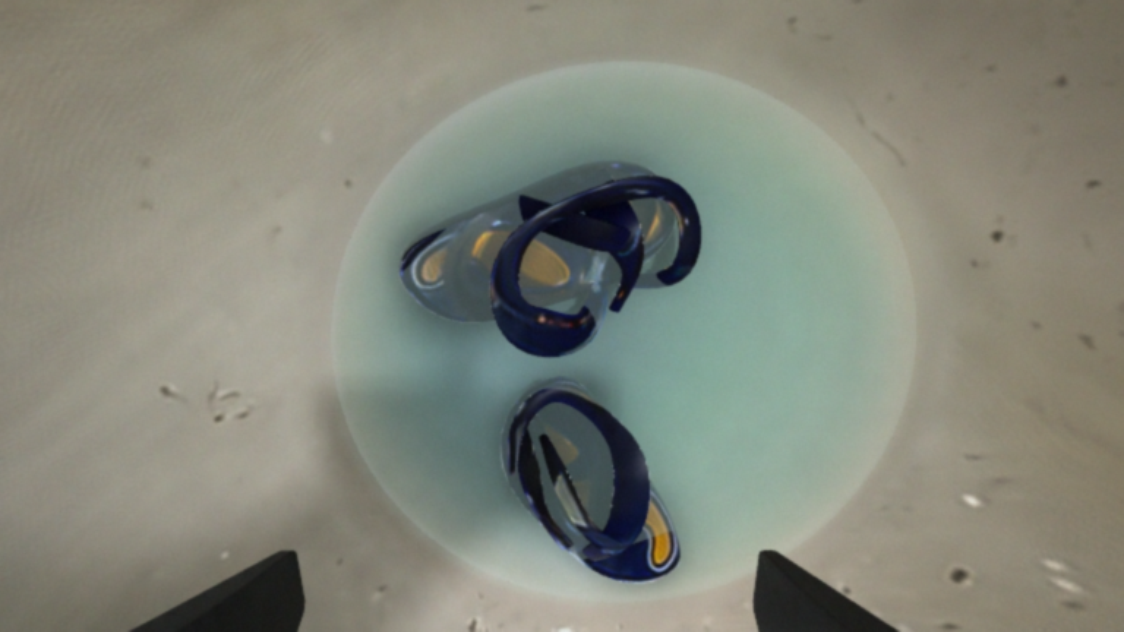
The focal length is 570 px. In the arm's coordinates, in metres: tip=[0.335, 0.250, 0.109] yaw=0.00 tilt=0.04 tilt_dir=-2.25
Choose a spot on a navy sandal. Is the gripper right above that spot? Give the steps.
Navy sandal: at (663, 549)
Spot straight below the gripper: (558, 299)
Error right in the image ≈ 0.060 m
Error up in the image ≈ -0.148 m
Image right, in the arm's axes = (cos(yaw), sin(yaw)) = (cos(0.00), sin(0.00)) = (1.000, 0.000)
Image up, in the arm's axes = (-sin(yaw), cos(yaw)) = (0.000, 1.000)
Move = error right × image right + error up × image up = 0.060 × (1.000, 0.000) + (-0.148) × (0.000, 1.000) = (0.060, -0.148) m
New position = tip + move = (0.335, 0.250) + (0.060, -0.148) = (0.395, 0.102) m
Length of the move = √(0.060² + (-0.148)²) = 0.160 m
Lined up (within 0.02 m)? 0.160 ≥ 0.02, so no
